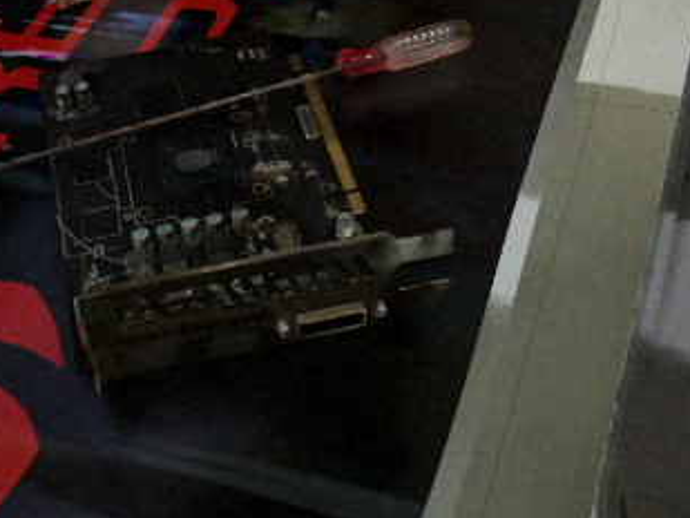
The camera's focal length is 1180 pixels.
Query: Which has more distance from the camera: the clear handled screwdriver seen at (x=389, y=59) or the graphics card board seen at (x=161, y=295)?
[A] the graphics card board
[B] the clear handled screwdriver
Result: [B] the clear handled screwdriver
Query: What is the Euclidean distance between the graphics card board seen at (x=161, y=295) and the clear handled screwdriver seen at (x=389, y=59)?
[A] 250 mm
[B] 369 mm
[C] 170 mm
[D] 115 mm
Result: [C] 170 mm
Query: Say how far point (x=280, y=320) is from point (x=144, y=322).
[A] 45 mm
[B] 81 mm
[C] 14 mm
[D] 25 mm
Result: [A] 45 mm
